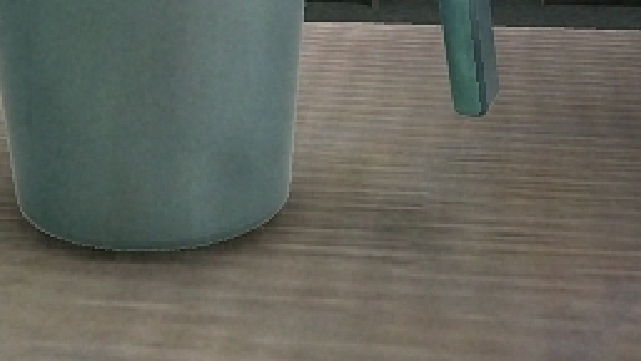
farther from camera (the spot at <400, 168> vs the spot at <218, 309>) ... The spot at <400, 168>
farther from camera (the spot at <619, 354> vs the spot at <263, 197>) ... The spot at <263, 197>
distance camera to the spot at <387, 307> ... 0.216 m
